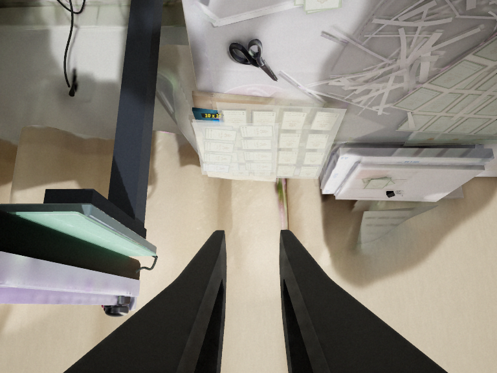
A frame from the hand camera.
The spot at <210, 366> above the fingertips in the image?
no
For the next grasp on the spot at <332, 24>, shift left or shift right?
right
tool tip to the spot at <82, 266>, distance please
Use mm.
422
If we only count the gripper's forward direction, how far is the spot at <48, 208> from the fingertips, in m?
0.212
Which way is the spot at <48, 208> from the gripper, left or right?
left
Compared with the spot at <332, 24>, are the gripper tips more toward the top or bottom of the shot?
bottom
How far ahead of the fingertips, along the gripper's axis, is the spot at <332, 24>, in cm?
43.5
